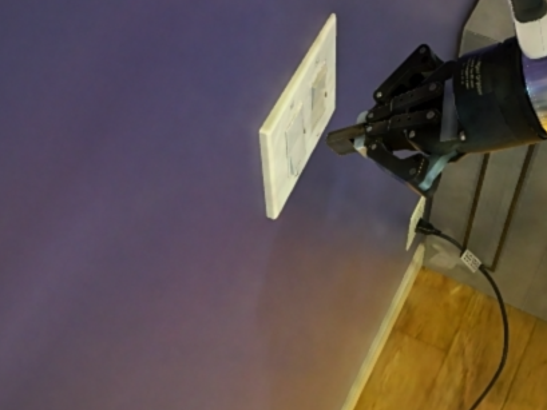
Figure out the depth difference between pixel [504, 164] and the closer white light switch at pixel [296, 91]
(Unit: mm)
827 millimeters

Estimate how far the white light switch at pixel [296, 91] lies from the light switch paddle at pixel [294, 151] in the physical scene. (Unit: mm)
64 millimeters

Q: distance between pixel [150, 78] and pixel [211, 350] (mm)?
354 millimeters

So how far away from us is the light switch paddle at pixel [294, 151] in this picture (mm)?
753 millimeters

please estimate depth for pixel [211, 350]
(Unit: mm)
787 millimeters

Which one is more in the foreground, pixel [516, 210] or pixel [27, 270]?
pixel [27, 270]

